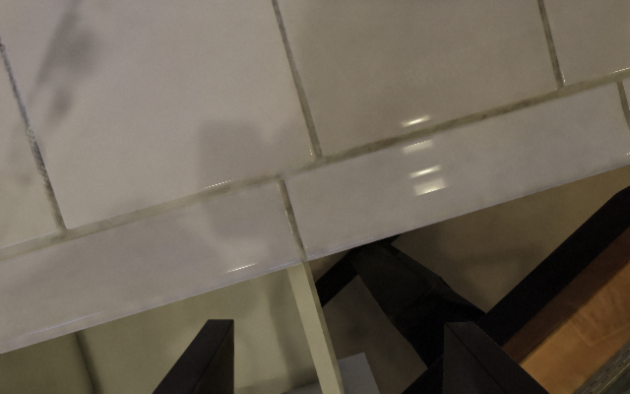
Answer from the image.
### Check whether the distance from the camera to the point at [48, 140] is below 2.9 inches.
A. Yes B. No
B

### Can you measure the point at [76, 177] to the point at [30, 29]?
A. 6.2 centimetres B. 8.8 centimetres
A

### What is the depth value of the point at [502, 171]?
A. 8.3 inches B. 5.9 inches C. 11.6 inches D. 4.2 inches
B

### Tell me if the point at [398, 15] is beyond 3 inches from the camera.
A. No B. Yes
B

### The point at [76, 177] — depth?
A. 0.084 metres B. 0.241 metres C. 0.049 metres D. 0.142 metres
D

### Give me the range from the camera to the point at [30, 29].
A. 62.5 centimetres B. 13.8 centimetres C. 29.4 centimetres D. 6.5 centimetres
B

